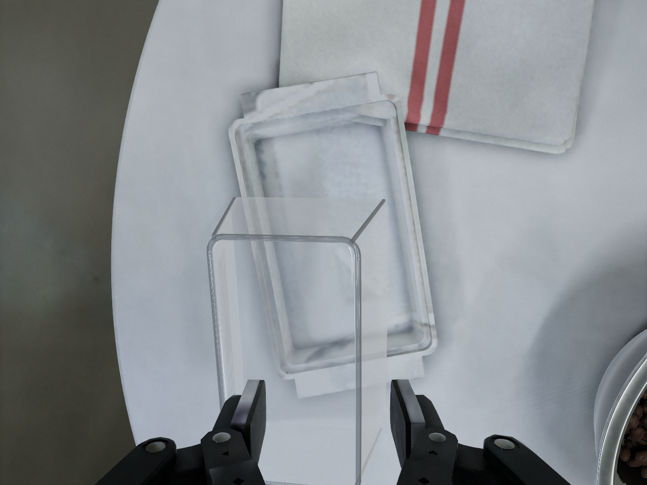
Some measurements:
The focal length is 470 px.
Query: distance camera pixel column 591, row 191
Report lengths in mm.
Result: About 294 mm
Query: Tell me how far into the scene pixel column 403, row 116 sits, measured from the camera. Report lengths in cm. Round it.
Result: About 27 cm
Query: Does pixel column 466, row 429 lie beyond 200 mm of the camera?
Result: Yes
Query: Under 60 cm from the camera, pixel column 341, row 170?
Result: Yes
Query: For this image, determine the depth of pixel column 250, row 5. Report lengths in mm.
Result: About 276 mm
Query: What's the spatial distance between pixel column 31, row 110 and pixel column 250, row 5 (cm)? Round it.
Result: About 91 cm
